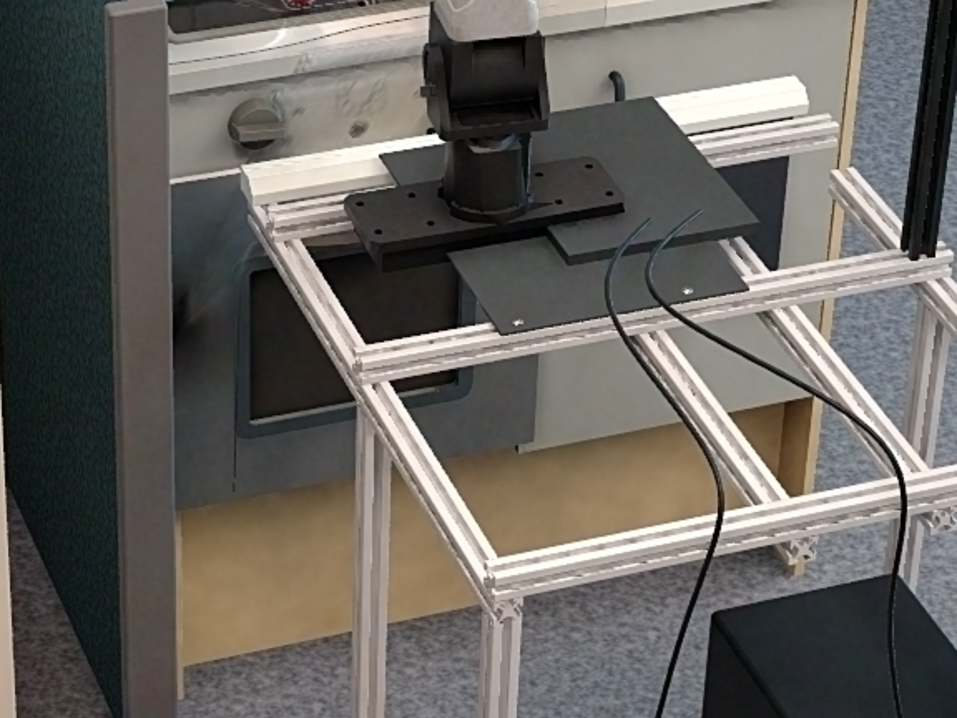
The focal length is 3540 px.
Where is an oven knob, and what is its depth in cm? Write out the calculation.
Position in the image: (258, 130)
Edges: (230, 136), (278, 112)
Span in pixels = sqrt((278 - 230)**2 + (136 - 112)**2) = 54 px
Physical span ~ 4.2 cm
Depth = focal length * physical span / span in pixels = 3540 * 4.2 / 54 = 275.3 cm
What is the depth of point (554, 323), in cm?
249.6
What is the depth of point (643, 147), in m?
2.688
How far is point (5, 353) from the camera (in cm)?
324.1
